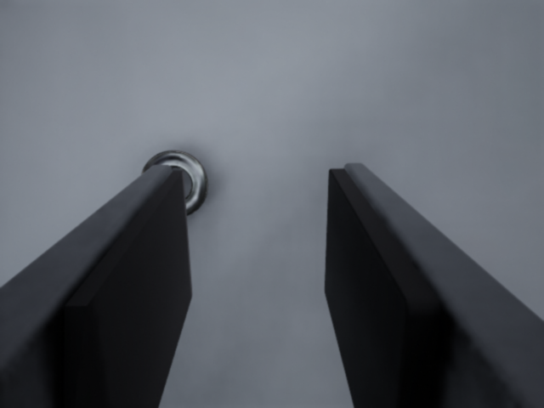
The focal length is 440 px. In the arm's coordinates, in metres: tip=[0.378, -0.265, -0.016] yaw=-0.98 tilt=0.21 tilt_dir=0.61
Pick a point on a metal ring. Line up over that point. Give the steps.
Metal ring: at (197, 197)
Where the gripper would land: (261, 208)
Offset right in the image ≈ -0.019 m
Offset up in the image ≈ 0.004 m
Image right, in the arm's axes = (cos(yaw), sin(yaw)) = (cos(-0.98), sin(-0.98)) = (0.557, -0.830)
Image up, in the arm's axes = (-sin(yaw), cos(yaw)) = (0.830, 0.557)
Move = offset right · image right + offset up · image up = -0.019 · (0.557, -0.830) + 0.004 · (0.830, 0.557) = (-0.007, 0.018) m
New position = tip + move = (0.378, -0.265) + (-0.007, 0.018) = (0.371, -0.247) m
Length of the move = √((-0.007)² + 0.018²) = 0.019 m
Already lined up (within 0.02 m)? 0.019 < 0.02, so yes
